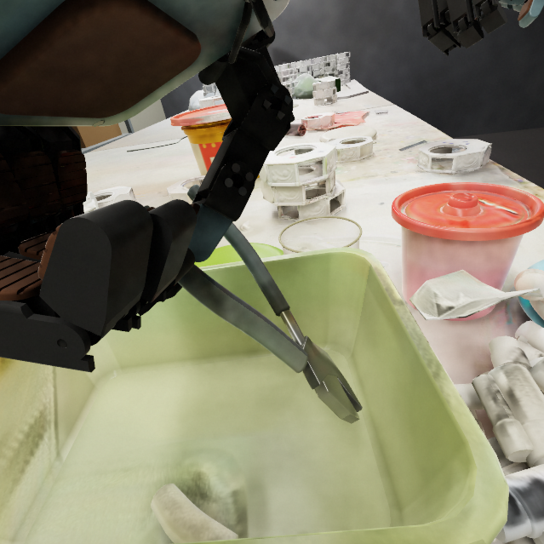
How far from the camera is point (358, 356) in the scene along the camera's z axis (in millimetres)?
267

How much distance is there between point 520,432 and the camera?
160mm

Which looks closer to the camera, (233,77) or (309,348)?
(233,77)

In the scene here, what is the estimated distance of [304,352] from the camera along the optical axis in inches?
6.82

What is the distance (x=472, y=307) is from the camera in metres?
0.204

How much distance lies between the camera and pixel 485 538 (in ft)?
0.341

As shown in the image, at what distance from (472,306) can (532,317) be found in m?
0.120

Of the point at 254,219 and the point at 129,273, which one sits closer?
the point at 129,273

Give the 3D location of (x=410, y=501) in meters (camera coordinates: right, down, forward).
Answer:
(0.073, 0.122, 0.172)

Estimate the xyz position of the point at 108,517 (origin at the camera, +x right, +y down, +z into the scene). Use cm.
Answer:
(-10.5, 15.8, 20.4)

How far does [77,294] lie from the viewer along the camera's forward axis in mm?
70

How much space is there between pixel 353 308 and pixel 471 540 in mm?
182

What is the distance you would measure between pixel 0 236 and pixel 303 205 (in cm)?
46.2

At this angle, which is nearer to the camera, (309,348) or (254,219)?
(309,348)

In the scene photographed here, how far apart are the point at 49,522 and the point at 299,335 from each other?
20.6 cm

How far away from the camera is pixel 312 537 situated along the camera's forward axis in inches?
4.33

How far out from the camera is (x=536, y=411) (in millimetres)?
163
